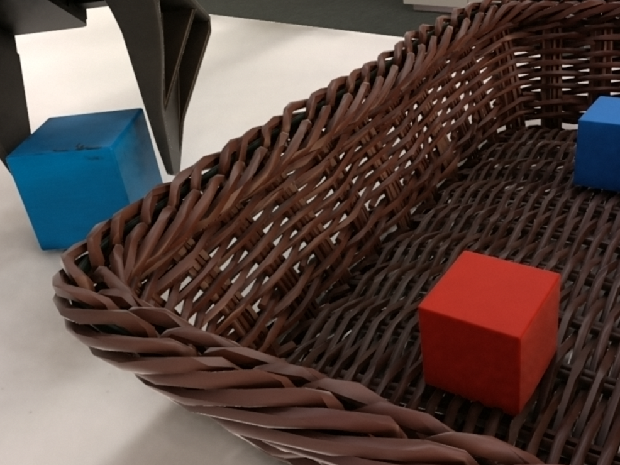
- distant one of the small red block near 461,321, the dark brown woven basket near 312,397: small red block
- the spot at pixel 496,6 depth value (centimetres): 35
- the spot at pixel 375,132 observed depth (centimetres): 28
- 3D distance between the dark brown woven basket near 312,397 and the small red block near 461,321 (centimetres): 7
